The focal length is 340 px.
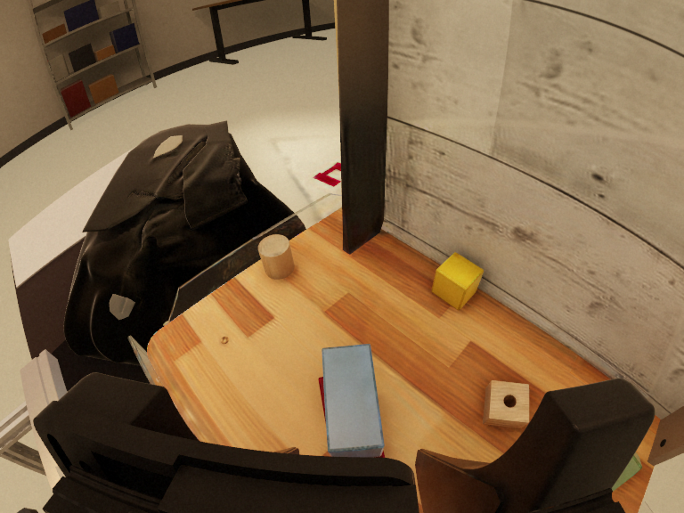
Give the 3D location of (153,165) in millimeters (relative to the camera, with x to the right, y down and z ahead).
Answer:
(-305, -148, 477)

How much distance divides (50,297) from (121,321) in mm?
150

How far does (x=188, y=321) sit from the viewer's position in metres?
0.27

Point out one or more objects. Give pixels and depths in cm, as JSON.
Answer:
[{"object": "wooden block", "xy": [519, 398], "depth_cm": 19.4}, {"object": "cylinder", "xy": [280, 258], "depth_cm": 28.0}, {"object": "yellow cube", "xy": [463, 278], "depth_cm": 24.9}, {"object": "blue rectangular block", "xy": [353, 404], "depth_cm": 16.0}]

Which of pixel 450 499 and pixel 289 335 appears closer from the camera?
pixel 450 499

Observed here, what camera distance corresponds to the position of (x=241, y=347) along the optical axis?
0.25 metres

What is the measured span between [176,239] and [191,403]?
0.22 m

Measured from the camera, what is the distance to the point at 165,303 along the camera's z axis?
404 millimetres

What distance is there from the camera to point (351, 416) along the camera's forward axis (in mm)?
156

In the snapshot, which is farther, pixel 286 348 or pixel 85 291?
pixel 85 291

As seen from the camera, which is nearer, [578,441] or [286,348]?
[578,441]

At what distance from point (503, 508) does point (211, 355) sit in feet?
0.78

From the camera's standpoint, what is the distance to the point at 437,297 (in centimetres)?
27.4

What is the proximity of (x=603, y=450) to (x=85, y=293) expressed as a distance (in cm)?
45.7

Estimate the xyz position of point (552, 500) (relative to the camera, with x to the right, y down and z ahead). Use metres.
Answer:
(0.037, 0.043, 0.040)

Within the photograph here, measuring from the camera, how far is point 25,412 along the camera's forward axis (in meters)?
0.20

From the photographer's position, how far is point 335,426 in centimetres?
15.3

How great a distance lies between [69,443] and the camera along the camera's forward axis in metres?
0.03
